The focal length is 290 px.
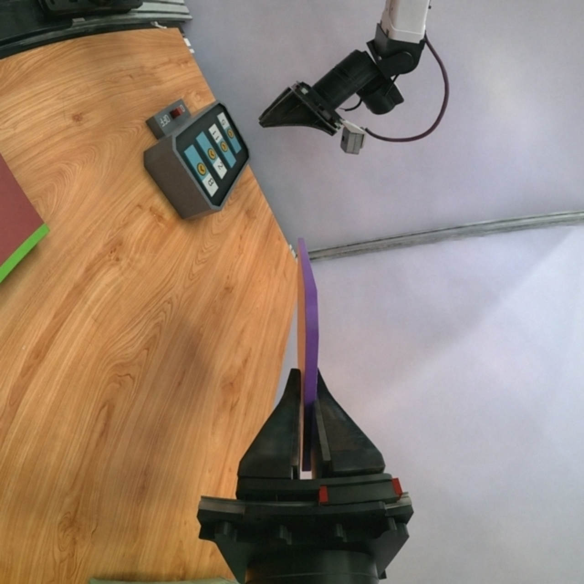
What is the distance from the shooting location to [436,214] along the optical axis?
0.71 meters

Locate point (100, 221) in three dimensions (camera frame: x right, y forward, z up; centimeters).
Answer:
(-21.0, 26.6, 7.7)

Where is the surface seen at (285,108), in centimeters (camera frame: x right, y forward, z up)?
(-1.0, 40.0, 29.0)

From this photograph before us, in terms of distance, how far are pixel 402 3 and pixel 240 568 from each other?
1.804 ft

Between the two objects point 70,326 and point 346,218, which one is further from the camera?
point 346,218

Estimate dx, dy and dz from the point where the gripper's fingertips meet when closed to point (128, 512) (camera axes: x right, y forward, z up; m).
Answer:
(-0.190, 0.050, -0.186)

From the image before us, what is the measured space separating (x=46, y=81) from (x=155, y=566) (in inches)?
22.83

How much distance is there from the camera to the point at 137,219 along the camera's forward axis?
12.52 inches

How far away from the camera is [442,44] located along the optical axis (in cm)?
39.3

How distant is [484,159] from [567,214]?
0.34m

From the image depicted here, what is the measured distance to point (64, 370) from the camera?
0.21 m

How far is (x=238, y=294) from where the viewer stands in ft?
1.69

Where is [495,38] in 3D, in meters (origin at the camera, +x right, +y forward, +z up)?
(0.429, 0.339, 0.535)

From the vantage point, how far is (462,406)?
0.43 meters

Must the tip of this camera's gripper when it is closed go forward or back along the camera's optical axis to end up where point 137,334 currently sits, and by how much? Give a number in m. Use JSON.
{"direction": "forward", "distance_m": 0.127}

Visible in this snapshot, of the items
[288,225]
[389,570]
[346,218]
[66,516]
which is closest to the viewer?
[66,516]

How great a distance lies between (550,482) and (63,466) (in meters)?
0.65

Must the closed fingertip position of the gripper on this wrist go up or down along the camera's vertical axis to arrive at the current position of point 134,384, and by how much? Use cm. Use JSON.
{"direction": "down", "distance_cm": 4.6}

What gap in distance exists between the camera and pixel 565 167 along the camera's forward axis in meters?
0.48

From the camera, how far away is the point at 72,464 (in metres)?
0.19

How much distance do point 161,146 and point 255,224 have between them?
12.26 inches

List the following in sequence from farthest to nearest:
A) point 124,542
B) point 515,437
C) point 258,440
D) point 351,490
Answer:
point 515,437
point 124,542
point 258,440
point 351,490

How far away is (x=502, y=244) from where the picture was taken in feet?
2.08

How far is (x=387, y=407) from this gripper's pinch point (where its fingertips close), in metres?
0.40

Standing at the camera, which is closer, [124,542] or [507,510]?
[124,542]

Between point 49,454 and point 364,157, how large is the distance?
2.526 feet

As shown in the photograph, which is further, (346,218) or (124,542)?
(346,218)
